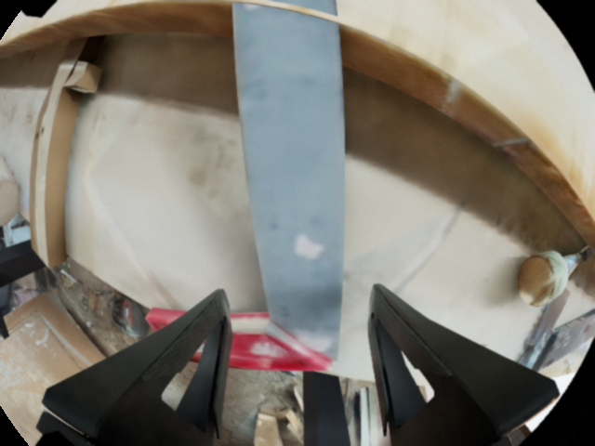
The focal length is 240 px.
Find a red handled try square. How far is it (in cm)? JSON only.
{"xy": [286, 221], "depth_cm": 9.7}
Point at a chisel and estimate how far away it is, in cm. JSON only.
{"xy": [540, 268], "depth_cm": 11.1}
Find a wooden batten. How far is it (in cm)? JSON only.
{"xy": [51, 230], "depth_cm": 11.5}
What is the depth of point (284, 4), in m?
0.060
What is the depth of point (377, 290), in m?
0.089
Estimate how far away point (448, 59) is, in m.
0.063
